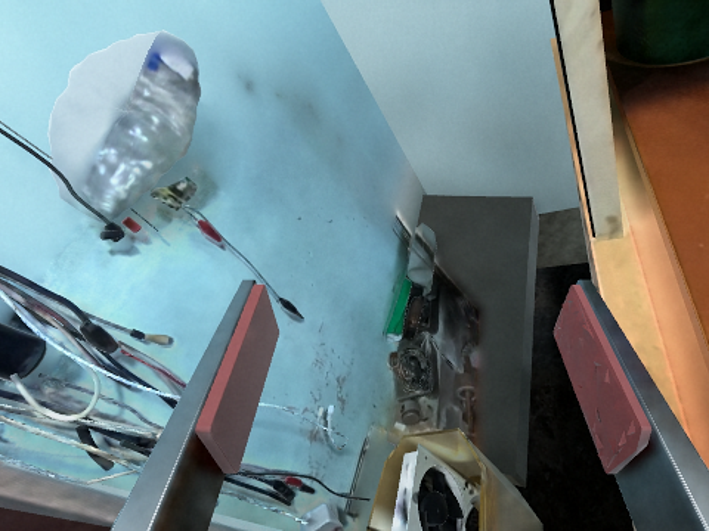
### Which object, the spot at pixel (x=559, y=217) or the spot at pixel (x=411, y=335), has more distance to the camera?
The spot at pixel (x=559, y=217).

### What distance separates the spot at pixel (x=618, y=306) from the camera? No need to be exact.
About 22 cm.

### The spot at pixel (x=468, y=96) is how far from the camera? No need to be exact.
About 100 cm.

### For my depth test, please say which of the spot at pixel (x=498, y=317) and the spot at pixel (x=471, y=154) is the farther object.
The spot at pixel (x=471, y=154).

### Give the 3D distance separating the spot at pixel (x=282, y=154) and the spot at pixel (x=498, y=317). No need to be exact.
About 64 cm.

### Compute the norm of the vector from the spot at pixel (x=559, y=217) to the spot at pixel (x=618, y=306). No need to be exact.
About 110 cm.

### how far away is the spot at pixel (x=411, y=335) from the spot at pixel (x=468, y=96)
No need to be exact.
About 63 cm.

